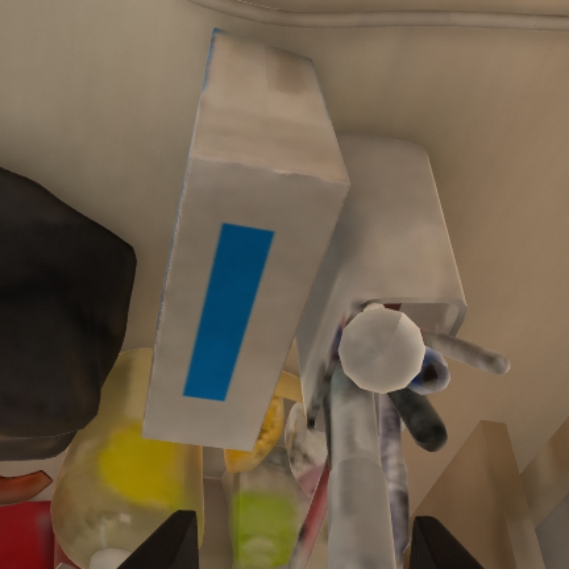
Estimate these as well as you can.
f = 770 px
State the lateral offset of the spot at x=81, y=244 with respect to the gripper tips. Use cm. Leave out the unit. Count right as positive.
-10.7
How far ahead, along the approach direction, is the thin pen at x=489, y=365 from the gripper fingers in cm? Leave out the unit.
12.7
how much do we shift the wrist sideways to center the fingers on the long white spoon
Use cm. Leave out the unit. Positive means right.
+1.7
